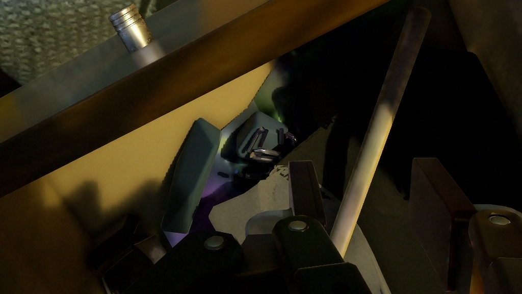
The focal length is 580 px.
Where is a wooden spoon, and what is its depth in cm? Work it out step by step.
Location: (417, 23)
Edge pixels: (368, 127), (388, 134)
Span in the image = √((388 - 368)² + (134 - 127)²) = 21 px
Physical span ≈ 1.1 cm
Depth = focal length · physical span / span in the image = 580 · 1.1 / 21 = 30.4 cm
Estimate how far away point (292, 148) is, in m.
0.359
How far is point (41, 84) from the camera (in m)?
0.319
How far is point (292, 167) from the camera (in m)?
0.161
